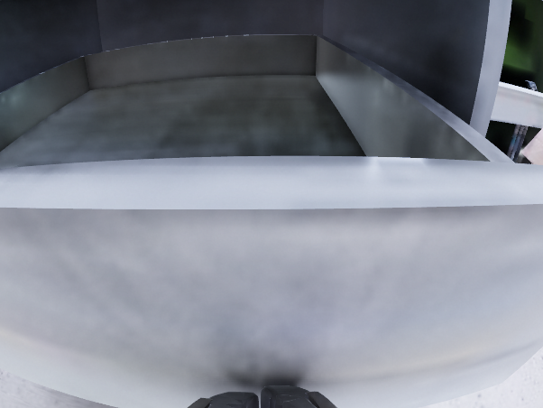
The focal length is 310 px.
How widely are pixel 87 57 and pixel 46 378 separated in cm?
64.1

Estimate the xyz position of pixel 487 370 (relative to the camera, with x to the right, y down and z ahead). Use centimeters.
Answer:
(10.5, 8.2, 10.8)

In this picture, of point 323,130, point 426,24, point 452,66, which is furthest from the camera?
point 323,130

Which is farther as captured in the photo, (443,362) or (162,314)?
(443,362)

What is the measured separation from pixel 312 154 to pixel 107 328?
0.782 ft

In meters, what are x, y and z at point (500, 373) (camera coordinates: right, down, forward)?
(0.123, 0.092, 0.116)

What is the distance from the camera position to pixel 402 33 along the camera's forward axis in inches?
9.39

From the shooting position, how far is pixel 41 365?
0.344 feet

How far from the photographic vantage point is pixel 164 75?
0.566m

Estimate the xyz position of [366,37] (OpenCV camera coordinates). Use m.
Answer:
(0.123, -0.213, 0.342)

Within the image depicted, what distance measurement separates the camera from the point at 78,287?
0.064 metres

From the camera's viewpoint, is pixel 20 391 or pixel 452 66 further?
pixel 20 391

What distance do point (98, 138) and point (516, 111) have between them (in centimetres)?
114.1

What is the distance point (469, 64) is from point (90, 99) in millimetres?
598

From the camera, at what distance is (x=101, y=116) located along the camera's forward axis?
402 mm

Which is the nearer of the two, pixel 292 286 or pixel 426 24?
pixel 292 286

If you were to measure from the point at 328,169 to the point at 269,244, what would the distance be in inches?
0.76

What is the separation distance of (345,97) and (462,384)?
0.320 m

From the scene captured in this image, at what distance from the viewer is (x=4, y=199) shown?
52 millimetres

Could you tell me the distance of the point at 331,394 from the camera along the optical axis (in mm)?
103

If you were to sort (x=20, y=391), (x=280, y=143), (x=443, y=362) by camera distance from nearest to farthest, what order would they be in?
(x=443, y=362)
(x=280, y=143)
(x=20, y=391)

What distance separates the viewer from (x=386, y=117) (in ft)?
0.733

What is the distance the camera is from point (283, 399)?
80mm
